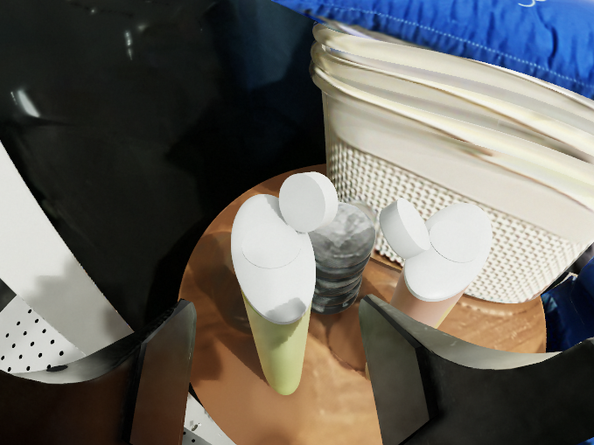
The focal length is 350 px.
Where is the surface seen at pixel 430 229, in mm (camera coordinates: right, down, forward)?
(93, 4, 232)

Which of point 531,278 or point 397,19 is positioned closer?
point 397,19

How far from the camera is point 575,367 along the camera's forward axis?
3.3cm

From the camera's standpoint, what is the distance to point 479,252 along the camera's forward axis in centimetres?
22.0

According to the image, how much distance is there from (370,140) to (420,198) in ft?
0.252

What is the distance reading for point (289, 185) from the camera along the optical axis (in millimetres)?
226

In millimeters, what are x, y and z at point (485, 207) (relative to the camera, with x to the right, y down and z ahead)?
(180, -17, 303)

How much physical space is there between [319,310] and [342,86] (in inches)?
9.51

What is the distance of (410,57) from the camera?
24.0 cm

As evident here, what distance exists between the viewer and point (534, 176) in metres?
0.253

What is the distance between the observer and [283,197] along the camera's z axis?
0.758 ft

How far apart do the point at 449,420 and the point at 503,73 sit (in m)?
0.237

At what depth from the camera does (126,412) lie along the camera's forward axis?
0.071 m

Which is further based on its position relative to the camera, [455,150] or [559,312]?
[559,312]

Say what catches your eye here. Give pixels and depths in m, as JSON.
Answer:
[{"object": "cream basket", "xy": [477, 113], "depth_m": 0.249}, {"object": "green bottle", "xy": [288, 260], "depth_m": 0.213}, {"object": "orange bottle", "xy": [435, 265], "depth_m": 0.211}]

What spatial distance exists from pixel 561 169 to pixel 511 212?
74 mm

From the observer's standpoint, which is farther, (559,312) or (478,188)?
(559,312)

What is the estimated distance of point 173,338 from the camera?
0.107 meters
